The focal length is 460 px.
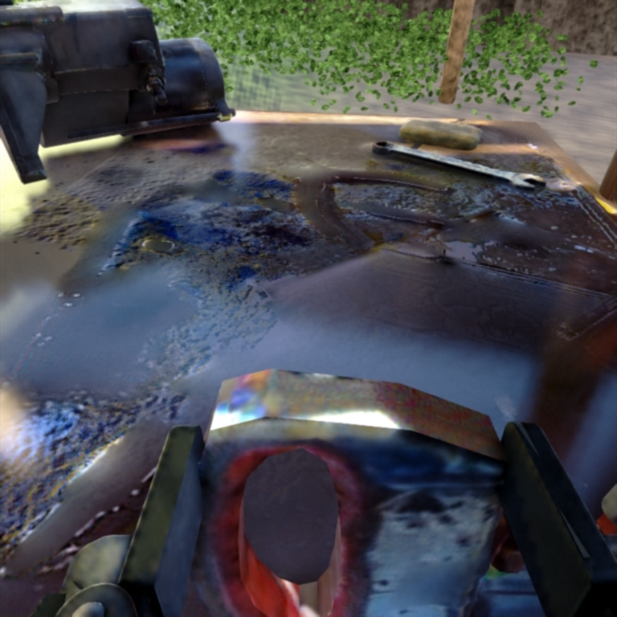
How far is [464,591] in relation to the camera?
0.14 meters

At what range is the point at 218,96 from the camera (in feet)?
2.09

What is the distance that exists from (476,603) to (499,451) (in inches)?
2.67

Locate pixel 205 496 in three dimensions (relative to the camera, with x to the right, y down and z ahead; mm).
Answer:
(-25, 45, 112)

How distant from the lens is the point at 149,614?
0.08m

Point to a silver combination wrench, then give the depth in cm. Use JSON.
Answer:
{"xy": [389, 146], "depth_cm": 59.3}

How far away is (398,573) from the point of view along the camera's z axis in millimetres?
132

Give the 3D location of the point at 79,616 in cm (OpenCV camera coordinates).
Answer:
(-3.5, 4.7, 7.0)

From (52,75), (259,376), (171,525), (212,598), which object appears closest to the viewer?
(171,525)

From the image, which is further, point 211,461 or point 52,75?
point 52,75

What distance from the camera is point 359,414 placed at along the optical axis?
0.10m

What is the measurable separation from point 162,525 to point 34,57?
0.52m

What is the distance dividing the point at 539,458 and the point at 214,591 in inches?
3.90

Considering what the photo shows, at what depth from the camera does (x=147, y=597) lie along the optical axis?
0.08 m

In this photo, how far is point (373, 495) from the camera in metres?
0.11

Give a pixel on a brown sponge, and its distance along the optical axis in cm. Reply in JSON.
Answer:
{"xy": [472, 134], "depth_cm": 61.5}

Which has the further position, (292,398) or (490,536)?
(490,536)

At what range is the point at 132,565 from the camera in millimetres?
80

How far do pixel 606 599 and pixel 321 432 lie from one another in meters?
0.06
